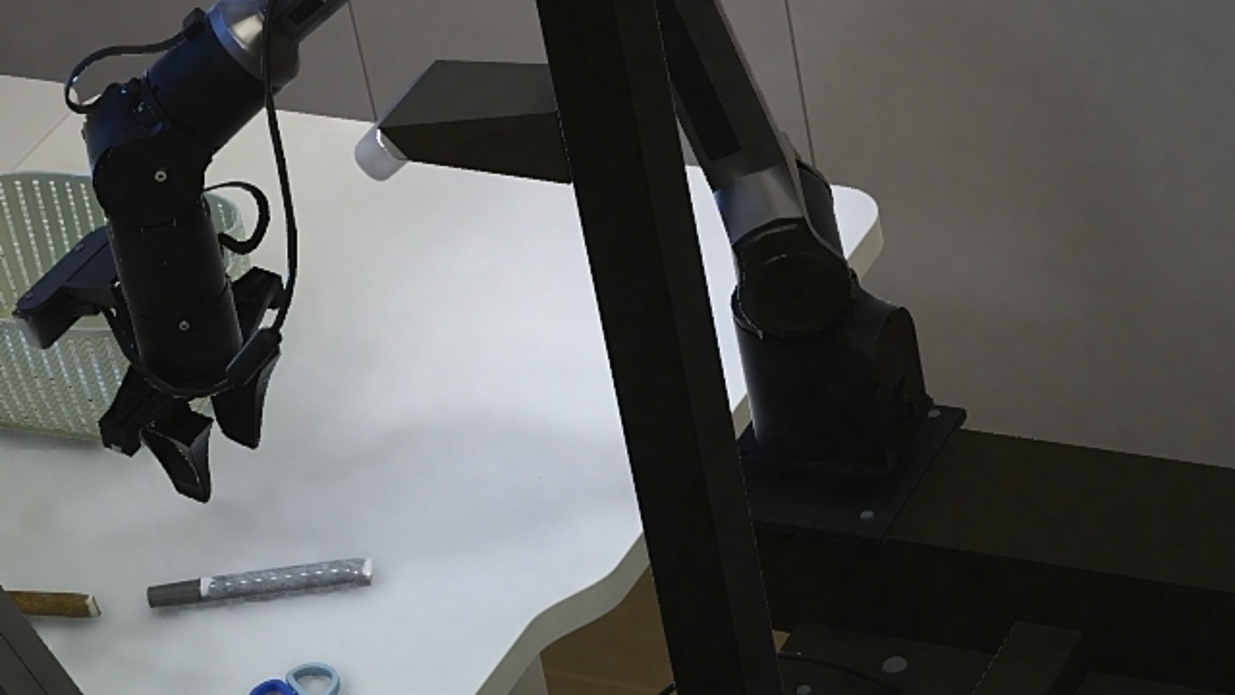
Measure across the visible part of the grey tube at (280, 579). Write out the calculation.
True size ≈ 9.9 cm
Endpoints: (200, 590), (372, 568)
Apparent size = √((372 - 200)² + (590 - 568)²) = 173 px
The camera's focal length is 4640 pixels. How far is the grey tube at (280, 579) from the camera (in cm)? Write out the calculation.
Depth = focal length · true size / apparent size = 4640 · 9.9 / 173 = 265.5 cm
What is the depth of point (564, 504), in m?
2.67
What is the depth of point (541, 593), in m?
2.61
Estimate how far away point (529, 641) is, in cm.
259.0
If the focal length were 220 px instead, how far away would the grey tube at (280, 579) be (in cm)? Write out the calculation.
Depth = focal length · true size / apparent size = 220 · 9.9 / 173 = 12.6 cm
